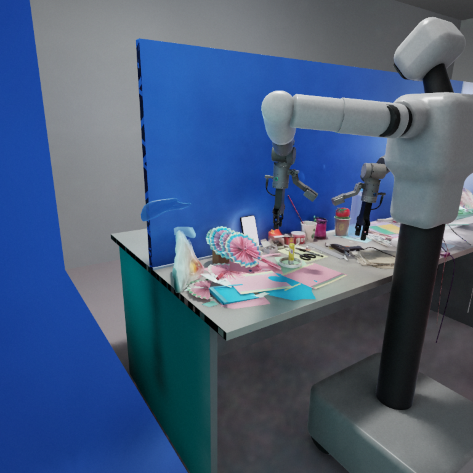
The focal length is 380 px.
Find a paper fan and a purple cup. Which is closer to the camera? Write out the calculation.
Paper fan: pixel (242, 252), depth ≈ 135.9 cm
Purple cup: pixel (319, 232), depth ≈ 173.7 cm
Depths: 135.9 < 173.7
Answer: paper fan
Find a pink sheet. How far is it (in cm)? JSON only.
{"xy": [310, 273], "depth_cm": 134.9}
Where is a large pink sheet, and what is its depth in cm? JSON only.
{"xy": [264, 282], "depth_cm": 126.4}
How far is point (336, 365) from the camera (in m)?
2.016
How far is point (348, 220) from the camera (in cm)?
177.4
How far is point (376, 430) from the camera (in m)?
1.260
